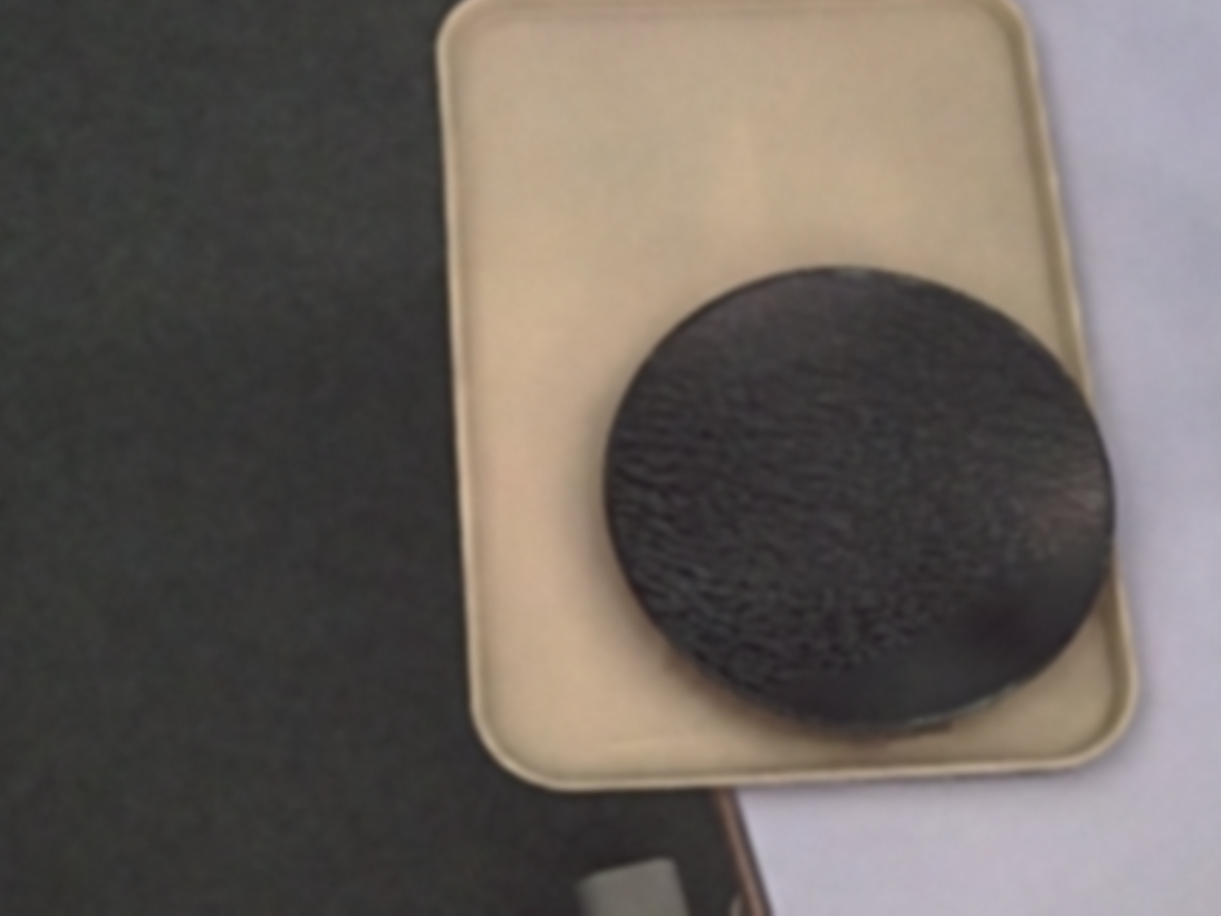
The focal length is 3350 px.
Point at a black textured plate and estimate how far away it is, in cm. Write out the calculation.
Position in the image: (931, 476)
Edge pixels: (630, 383), (1089, 613)
Size in pixels = sqrt((1089 - 630)^2 + (613 - 383)^2) = 513 px
Real size: about 20.7 cm
Distance from the camera = focal length * real size / size in pixels = 3350 * 20.7 / 513 = 135.2 cm
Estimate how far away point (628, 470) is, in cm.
136.0
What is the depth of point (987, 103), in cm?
149.2
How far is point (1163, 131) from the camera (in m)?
1.491
